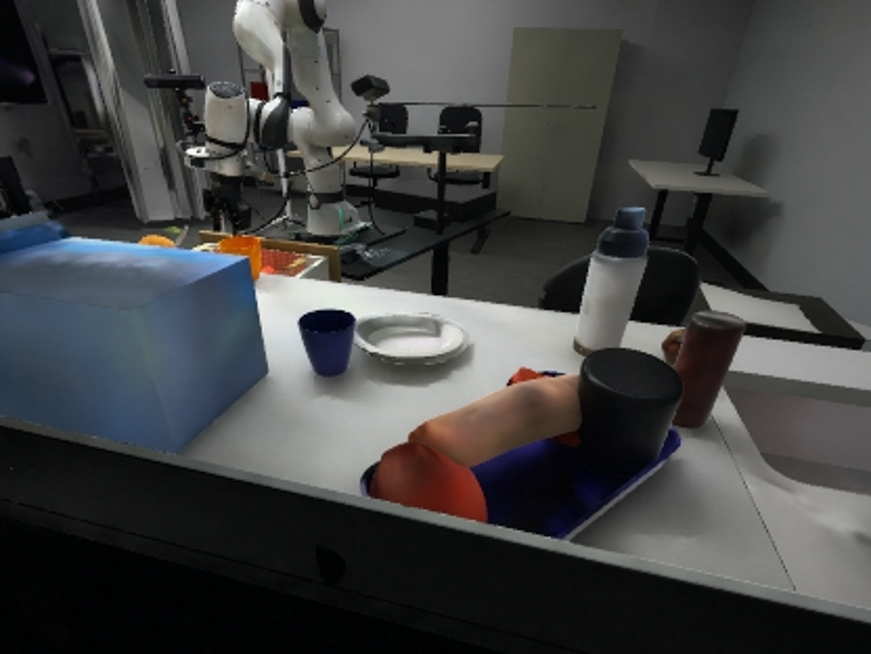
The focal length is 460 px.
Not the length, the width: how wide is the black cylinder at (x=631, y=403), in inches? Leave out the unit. 3.8
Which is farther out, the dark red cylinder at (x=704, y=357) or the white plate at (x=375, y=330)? white plate
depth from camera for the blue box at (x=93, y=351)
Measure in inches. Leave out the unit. 18.3
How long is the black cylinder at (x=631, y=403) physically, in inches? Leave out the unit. 5.6
